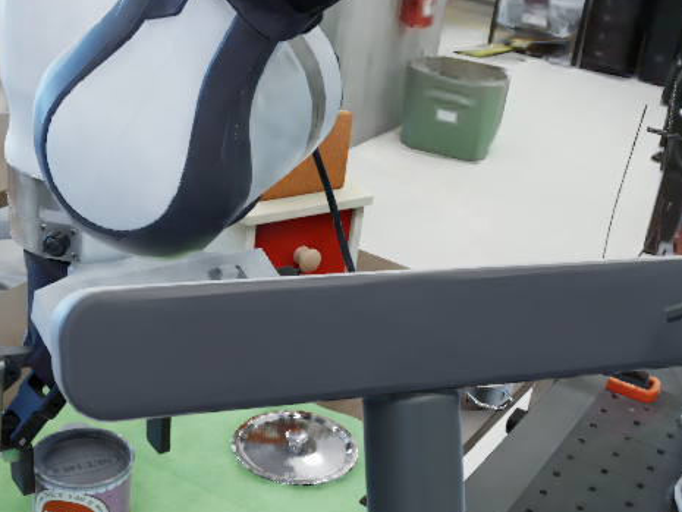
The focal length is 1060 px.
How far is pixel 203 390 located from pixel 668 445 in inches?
22.99

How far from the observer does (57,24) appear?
0.526 meters

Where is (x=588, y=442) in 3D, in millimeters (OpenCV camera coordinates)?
(175, 132, 744)

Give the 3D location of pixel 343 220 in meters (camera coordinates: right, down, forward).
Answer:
(0.003, -0.034, 1.037)

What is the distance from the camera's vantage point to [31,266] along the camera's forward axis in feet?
1.979

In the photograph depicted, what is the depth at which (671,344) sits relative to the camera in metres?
0.283

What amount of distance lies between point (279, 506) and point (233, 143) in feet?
1.278

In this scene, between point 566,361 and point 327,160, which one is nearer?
point 566,361

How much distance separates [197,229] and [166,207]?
0.018 m

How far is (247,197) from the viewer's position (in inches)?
18.66

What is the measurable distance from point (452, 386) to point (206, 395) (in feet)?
0.204

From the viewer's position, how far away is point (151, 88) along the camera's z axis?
0.430 metres

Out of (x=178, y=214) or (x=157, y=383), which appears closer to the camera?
(x=157, y=383)

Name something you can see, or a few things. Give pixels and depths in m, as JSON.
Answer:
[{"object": "silver pot lid", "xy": [282, 448], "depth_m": 0.814}]

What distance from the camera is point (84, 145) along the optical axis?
440 millimetres

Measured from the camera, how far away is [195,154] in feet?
1.427

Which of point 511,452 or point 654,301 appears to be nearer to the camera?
point 654,301

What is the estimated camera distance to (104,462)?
699 millimetres
